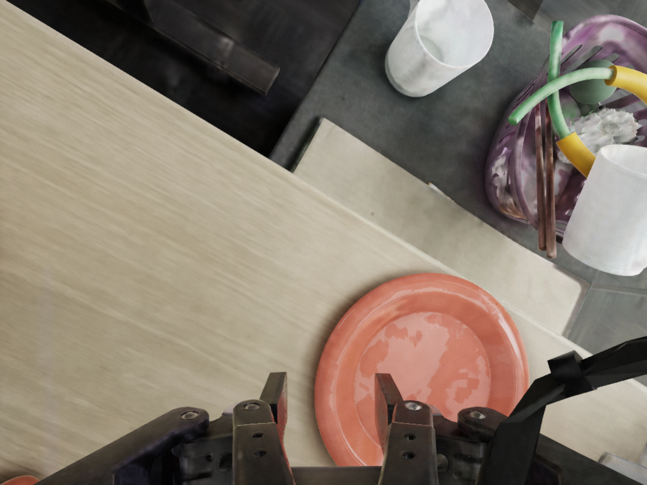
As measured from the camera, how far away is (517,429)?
0.07 meters

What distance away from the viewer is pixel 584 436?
0.888ft

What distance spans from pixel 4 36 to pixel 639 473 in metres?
0.45

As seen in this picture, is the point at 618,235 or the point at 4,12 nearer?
the point at 4,12

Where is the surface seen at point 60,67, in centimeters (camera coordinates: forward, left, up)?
(20.6, 13.3, 8.9)

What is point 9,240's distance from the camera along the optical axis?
0.664 feet

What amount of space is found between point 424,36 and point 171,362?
0.39 m

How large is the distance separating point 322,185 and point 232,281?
0.20 metres

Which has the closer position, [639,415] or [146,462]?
[146,462]

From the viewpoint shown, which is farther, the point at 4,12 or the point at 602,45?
the point at 602,45

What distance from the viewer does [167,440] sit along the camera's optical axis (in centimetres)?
11.0

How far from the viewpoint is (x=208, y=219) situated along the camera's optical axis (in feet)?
0.73

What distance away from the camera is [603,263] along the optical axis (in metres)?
0.32

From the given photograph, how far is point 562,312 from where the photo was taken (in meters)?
0.46

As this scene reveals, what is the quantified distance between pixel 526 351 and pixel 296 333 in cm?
15.0

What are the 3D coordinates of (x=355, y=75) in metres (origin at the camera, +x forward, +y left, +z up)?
(0.412, -0.032, 0.169)

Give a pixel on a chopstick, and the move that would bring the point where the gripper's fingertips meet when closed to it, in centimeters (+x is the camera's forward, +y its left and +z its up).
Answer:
(541,221), offset (17.8, -18.6, 8.3)

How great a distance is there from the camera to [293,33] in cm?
96.1
